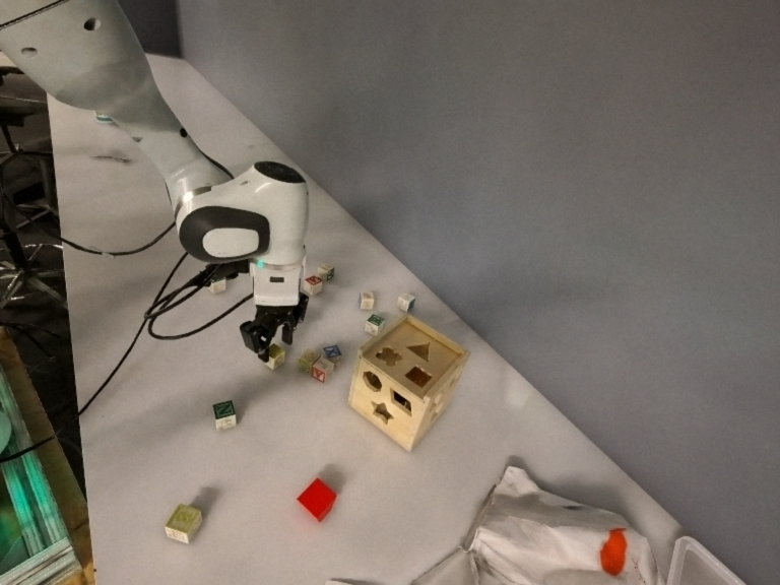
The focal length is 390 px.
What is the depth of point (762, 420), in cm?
53.5
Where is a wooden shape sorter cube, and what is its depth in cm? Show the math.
Pixel: (411, 336)
Opposite edges: (369, 420), (438, 332)
Apparent span = √((438 - 369)² + (420 - 332)²) = 112 px
Actual span ≈ 19.7 cm
Distance from the camera = focal length × actual span / apparent span = 390 × 19.7 / 112 = 68.6 cm
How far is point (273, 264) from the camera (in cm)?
58.3
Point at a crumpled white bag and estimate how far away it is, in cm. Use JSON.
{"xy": [511, 521], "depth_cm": 56.7}
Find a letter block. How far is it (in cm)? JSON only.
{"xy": [190, 522], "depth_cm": 49.8}
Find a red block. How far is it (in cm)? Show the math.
Pixel: (312, 500)
Opposite edges: (306, 487), (330, 510)
Apparent span = √((330 - 306)² + (510 - 487)²) = 33 px
Actual span ≈ 4.6 cm
Distance from the camera = focal length × actual span / apparent span = 390 × 4.6 / 33 = 54.4 cm
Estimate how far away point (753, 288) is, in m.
0.513
